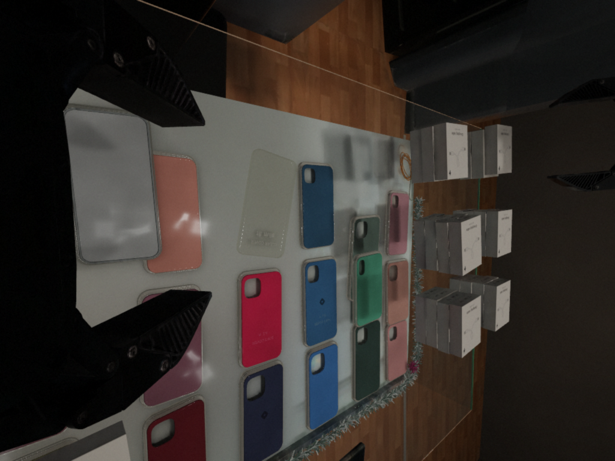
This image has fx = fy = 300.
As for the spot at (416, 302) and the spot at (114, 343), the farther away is the spot at (416, 302).
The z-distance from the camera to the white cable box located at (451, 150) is 43.4 centimeters.
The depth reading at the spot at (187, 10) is 63.0 centimeters.
